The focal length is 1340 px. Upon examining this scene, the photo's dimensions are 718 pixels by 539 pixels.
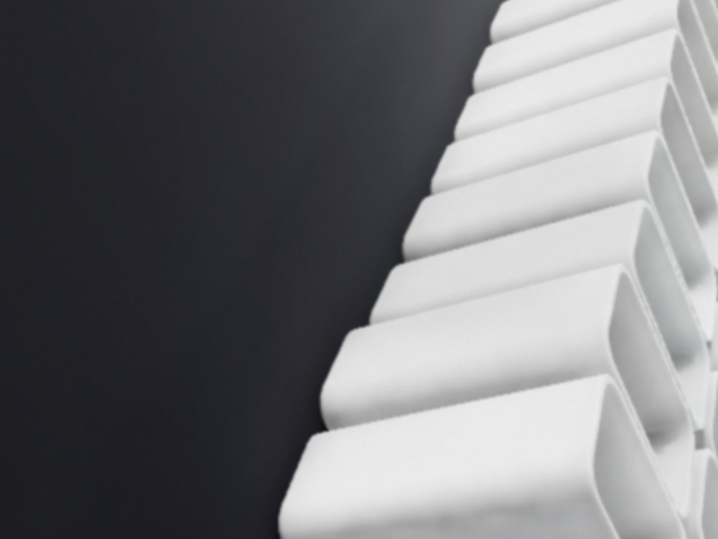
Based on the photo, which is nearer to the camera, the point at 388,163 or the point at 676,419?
the point at 676,419

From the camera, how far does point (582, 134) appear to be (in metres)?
0.264

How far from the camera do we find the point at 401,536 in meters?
0.187

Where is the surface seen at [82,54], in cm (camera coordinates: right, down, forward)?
(-3.8, -2.9, 18.1)

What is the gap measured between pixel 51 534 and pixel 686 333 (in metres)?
0.133

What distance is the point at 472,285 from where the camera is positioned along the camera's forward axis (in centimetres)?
23.0

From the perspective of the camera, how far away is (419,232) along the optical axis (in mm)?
258

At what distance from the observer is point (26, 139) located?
166 mm

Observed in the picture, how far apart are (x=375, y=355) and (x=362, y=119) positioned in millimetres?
58

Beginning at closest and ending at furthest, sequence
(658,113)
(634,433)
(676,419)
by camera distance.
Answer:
1. (634,433)
2. (676,419)
3. (658,113)

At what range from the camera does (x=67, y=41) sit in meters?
0.178

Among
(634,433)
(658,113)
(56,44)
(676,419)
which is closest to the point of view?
(56,44)

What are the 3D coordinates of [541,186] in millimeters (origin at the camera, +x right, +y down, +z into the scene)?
(34, -15, 251)

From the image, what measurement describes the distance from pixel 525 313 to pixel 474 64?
0.126 meters

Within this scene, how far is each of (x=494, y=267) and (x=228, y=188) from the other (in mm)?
52

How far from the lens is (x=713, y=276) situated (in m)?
0.266

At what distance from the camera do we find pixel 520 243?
0.775 feet

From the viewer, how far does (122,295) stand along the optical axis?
0.577 feet

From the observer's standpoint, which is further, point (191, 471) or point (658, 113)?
point (658, 113)

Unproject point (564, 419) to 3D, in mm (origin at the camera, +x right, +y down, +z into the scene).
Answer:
(28, 20, 184)

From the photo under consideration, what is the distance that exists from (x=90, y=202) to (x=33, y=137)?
1.2 cm

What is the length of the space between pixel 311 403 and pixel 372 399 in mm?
10
